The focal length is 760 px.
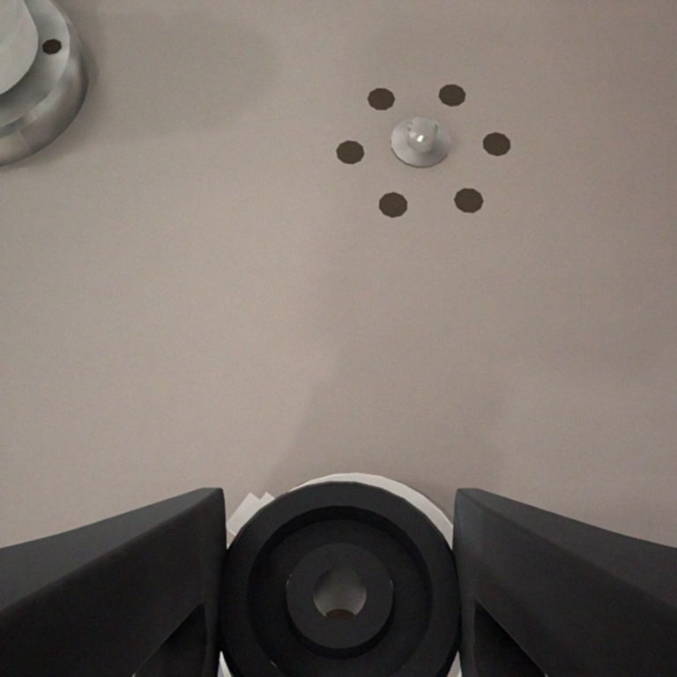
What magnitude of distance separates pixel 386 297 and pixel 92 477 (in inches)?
3.12

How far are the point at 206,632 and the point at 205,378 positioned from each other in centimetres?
10.2

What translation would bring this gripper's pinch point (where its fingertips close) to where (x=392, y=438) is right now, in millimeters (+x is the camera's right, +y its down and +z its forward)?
(12, -1, 80)

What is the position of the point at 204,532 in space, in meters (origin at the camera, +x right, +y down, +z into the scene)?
(-0.013, 0.019, 0.076)

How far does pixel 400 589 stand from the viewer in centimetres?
8.8

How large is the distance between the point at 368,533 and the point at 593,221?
129 mm

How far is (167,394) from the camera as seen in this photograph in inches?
6.86

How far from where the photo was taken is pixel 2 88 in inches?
7.43

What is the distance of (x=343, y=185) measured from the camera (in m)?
0.20

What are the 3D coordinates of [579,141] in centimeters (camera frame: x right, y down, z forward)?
(6.4, -5.2, 20.2)

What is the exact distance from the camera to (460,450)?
0.17m

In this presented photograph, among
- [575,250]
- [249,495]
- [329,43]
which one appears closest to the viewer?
[249,495]

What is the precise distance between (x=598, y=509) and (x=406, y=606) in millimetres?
92

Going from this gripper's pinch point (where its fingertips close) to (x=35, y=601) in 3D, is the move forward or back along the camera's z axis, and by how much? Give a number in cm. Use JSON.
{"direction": "back", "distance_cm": 5.3}

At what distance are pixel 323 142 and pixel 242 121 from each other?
2.3cm

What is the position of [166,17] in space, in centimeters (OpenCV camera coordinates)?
(-5.0, -9.2, 21.8)

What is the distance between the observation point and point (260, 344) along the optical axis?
179 millimetres

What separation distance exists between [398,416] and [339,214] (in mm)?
55

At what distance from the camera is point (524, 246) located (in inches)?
7.46

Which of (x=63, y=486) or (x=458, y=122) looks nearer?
(x=63, y=486)

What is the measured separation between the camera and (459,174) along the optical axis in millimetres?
198

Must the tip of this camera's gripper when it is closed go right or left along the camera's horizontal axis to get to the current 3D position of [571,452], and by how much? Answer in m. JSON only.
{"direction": "right", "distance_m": 0.052}

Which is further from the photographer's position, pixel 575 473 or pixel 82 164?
pixel 82 164

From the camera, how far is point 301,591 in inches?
3.37

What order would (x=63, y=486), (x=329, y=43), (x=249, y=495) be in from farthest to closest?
(x=329, y=43) > (x=63, y=486) > (x=249, y=495)

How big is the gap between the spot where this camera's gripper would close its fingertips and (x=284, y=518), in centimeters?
0.7

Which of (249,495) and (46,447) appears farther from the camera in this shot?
(46,447)
